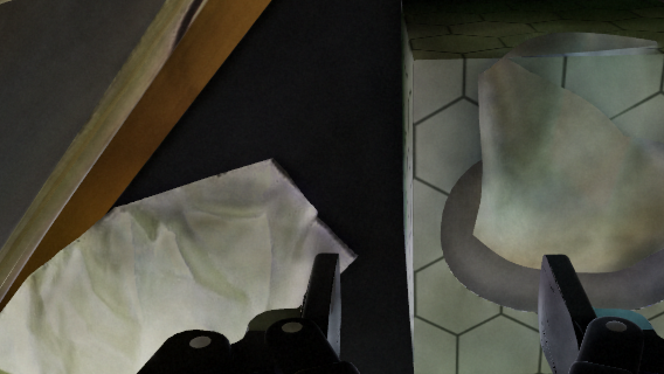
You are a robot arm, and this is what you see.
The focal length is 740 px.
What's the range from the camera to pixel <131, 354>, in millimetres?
393 mm

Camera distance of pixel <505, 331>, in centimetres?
24 cm

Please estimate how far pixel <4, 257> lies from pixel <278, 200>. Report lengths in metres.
0.83 m

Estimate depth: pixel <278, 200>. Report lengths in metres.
0.37 m

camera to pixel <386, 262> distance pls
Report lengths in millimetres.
380 mm

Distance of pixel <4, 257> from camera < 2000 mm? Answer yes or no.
yes

